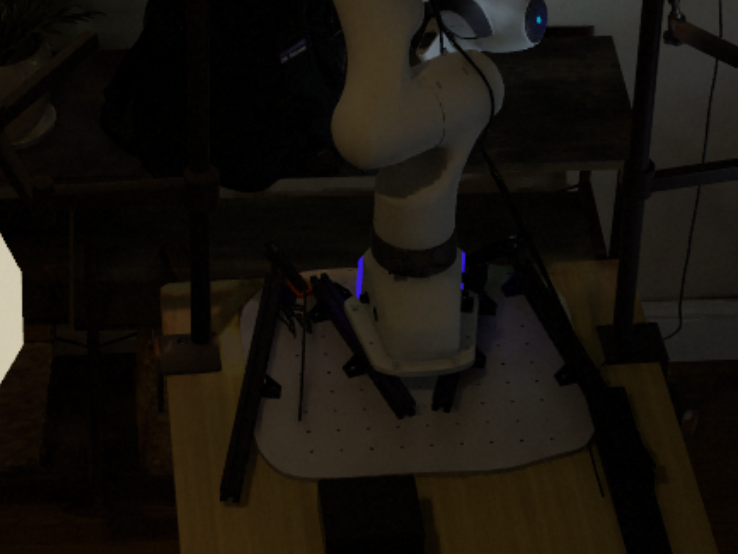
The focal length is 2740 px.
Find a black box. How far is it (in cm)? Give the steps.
Pixel: (350, 530)
Endpoints: (320, 523), (422, 517)
Size in the image = √((422 − 320)² + (523 − 517)²) = 102 px
Physical size ≈ 12.9 cm
Depth = focal length × physical size ÷ size in the image = 2740 × 12.9 ÷ 102 = 346.5 cm
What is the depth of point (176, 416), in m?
3.705
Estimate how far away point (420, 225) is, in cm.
367.1
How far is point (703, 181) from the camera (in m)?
3.645
